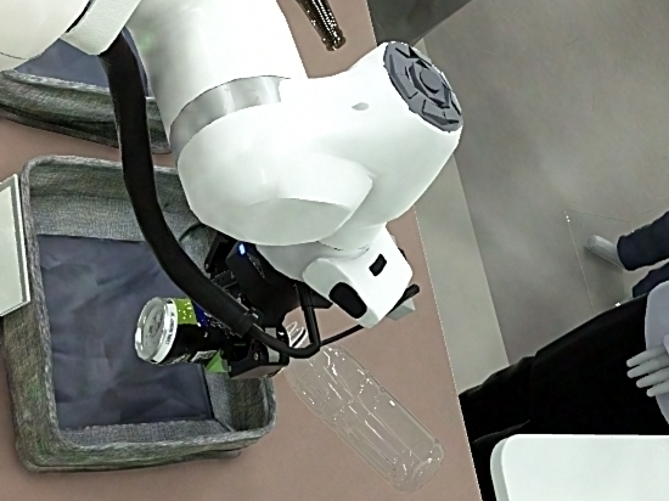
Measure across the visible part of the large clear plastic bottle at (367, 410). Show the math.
Physical span ≈ 7.5 cm
Edge pixels: (340, 438), (388, 390)
Span in pixels = sqrt((388 - 340)^2 + (438 - 390)^2) = 68 px
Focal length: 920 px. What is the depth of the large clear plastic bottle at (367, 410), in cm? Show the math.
Distance = focal length * physical span / span in pixels = 920 * 7.5 / 68 = 101.5 cm
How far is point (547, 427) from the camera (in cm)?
168.8
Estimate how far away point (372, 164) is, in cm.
56.1
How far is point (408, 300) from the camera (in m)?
0.761
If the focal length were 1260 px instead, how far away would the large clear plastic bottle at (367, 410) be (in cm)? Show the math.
Distance = focal length * physical span / span in pixels = 1260 * 7.5 / 68 = 139.0 cm
